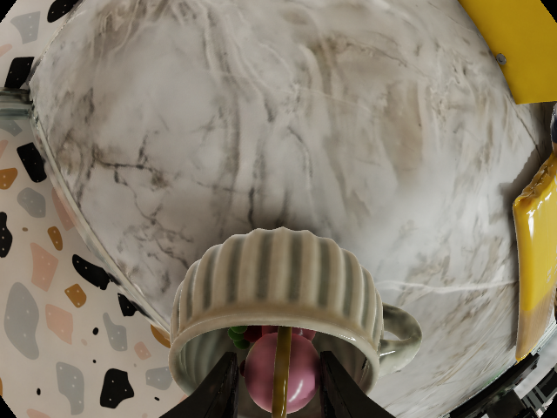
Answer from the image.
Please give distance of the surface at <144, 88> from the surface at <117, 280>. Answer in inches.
Just about 7.5 in.

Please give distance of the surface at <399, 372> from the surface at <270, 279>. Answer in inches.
Just about 7.9 in.

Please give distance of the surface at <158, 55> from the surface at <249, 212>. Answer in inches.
Just about 4.6 in.

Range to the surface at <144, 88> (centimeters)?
The camera is 11.3 cm from the surface at <144, 88>.

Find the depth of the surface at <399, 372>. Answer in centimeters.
16.2 cm from the camera.

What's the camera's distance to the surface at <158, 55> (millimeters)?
108 mm, roughly.

